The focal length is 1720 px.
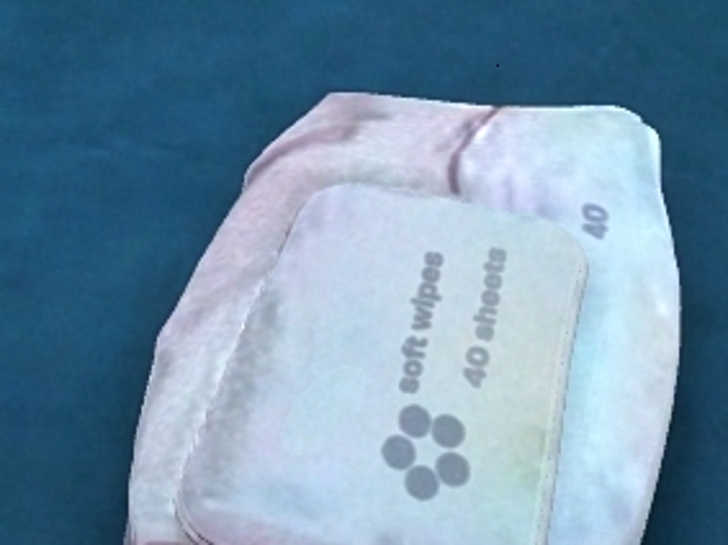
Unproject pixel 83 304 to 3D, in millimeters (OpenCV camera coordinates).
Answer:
(-63, 7, 387)

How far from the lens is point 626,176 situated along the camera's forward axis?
0.377 metres

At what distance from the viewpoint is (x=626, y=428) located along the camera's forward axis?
33.2cm

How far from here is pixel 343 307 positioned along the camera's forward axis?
34.4 cm

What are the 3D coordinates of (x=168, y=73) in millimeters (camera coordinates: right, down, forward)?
(-51, -52, 446)

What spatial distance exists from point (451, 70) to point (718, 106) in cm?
6.8

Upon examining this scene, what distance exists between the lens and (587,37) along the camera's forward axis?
0.454 m

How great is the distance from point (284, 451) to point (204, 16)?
17.8 centimetres

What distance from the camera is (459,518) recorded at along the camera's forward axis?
0.306 m

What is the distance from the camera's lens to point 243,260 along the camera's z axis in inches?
14.15

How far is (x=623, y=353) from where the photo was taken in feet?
1.125

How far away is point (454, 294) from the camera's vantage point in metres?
0.344

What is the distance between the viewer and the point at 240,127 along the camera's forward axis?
43.0 cm

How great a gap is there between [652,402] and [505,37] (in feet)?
0.478

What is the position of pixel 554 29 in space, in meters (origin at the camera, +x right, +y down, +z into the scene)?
(0.050, -0.064, 0.456)
